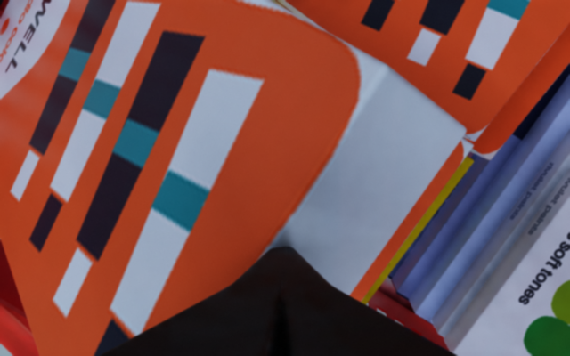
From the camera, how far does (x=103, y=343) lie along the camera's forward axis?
0.133 metres

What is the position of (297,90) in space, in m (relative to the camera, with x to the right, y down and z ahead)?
(0.003, -0.018, 0.114)

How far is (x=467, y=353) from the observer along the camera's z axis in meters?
0.335

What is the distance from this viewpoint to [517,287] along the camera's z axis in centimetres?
32.6

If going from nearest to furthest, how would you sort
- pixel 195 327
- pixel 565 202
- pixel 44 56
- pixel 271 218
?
pixel 195 327
pixel 271 218
pixel 44 56
pixel 565 202

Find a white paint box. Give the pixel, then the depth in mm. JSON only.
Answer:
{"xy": [450, 315], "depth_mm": 353}

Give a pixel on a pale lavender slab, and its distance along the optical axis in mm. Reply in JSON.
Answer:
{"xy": [464, 248], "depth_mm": 365}

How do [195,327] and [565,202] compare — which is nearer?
[195,327]

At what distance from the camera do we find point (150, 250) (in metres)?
0.131

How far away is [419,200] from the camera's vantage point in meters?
0.287

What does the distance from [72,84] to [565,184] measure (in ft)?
0.899

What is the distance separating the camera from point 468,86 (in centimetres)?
28.3

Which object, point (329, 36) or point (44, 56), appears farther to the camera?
point (44, 56)

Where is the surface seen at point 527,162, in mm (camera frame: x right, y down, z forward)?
(152, -10, 353)

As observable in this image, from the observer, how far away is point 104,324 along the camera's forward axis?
13.5 centimetres

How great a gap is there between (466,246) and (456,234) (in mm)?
21

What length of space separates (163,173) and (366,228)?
5.1cm

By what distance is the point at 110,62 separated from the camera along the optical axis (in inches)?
6.74

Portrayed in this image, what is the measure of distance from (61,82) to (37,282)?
0.069 meters
